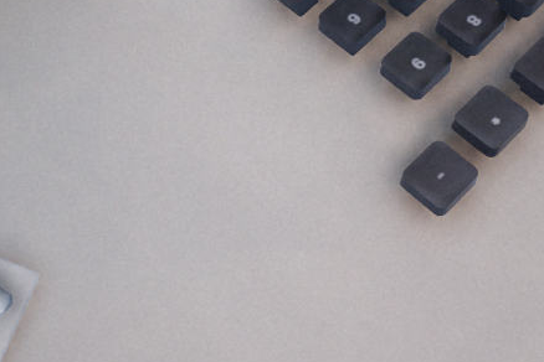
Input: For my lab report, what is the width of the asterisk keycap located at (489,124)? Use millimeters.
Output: About 16 millimeters
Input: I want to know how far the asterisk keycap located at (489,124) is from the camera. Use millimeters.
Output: About 174 millimeters
